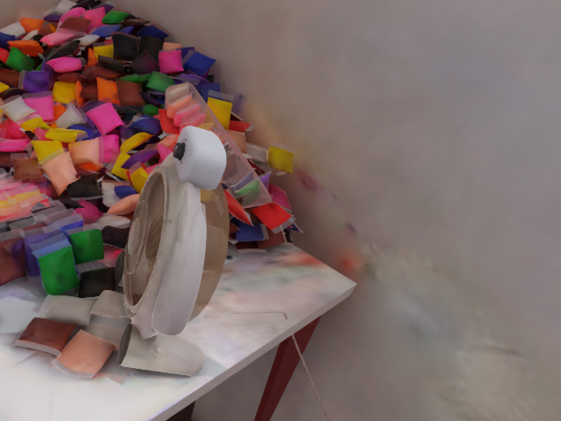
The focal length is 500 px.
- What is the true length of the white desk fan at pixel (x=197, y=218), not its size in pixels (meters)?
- approx. 0.303 m
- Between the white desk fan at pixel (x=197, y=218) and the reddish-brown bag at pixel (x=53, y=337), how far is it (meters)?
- approx. 0.251 m
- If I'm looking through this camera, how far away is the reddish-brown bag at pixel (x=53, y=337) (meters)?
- approx. 0.636 m
